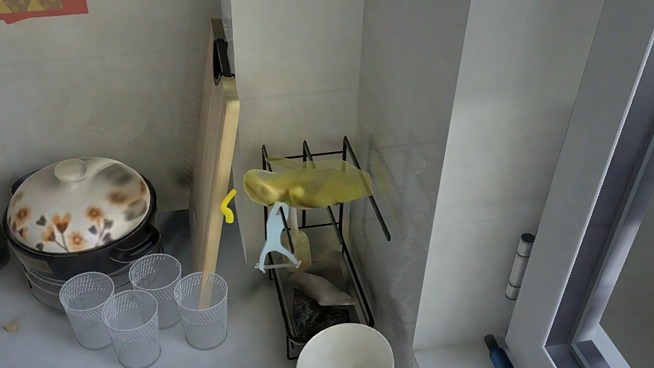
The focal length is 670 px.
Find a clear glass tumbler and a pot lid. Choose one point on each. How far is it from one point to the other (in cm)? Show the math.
Clear glass tumbler: pixel (77, 303), depth ~ 102.4 cm
Pot lid: pixel (102, 186), depth ~ 103.7 cm
Gap across the image ~ 18.2 cm
Depth gap = 103.7 - 102.4 = 1.3 cm
Total distance = sqrt(gap across the image**2 + depth gap**2) = sqrt(18.2**2 + 1.3**2) = 18.2 cm
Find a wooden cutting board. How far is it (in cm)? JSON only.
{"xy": [207, 237], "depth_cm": 96.4}
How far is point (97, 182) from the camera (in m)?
1.043
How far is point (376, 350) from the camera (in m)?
0.903
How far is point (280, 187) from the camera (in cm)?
86.3
